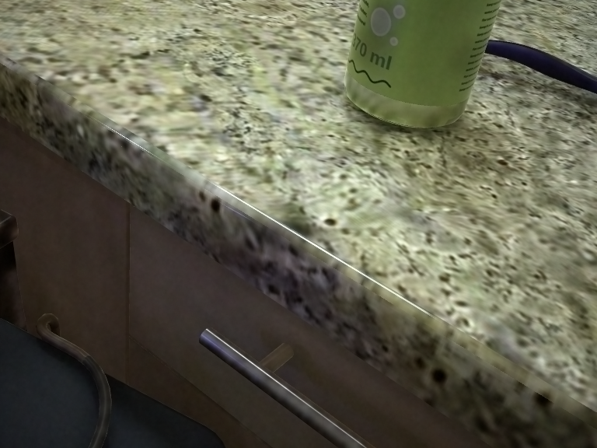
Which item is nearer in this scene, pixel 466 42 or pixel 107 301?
pixel 466 42

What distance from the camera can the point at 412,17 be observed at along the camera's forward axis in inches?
11.88

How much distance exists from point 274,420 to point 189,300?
81 millimetres

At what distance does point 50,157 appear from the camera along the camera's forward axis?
40.1cm

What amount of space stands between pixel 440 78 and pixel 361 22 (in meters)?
0.048

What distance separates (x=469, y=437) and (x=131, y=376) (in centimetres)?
25.4

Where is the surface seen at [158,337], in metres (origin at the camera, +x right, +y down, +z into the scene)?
(-0.087, 0.070, 0.407)

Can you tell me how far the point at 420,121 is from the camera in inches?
13.04

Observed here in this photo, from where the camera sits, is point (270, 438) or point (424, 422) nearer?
point (424, 422)

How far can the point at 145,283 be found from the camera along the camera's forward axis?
15.39 inches

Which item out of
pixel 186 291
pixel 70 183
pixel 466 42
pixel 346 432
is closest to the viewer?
pixel 346 432

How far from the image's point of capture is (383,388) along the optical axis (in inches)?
11.80

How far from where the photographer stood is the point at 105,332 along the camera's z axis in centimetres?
44.8

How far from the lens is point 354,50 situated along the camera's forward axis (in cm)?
33.6

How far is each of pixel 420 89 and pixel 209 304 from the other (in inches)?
6.25

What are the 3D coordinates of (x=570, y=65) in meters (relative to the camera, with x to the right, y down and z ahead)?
(0.167, -0.097, 0.403)

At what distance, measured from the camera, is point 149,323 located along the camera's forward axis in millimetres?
407

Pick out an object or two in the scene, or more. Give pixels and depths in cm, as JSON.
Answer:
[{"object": "purple bathroom utensil", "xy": [535, 60], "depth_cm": 40.4}]
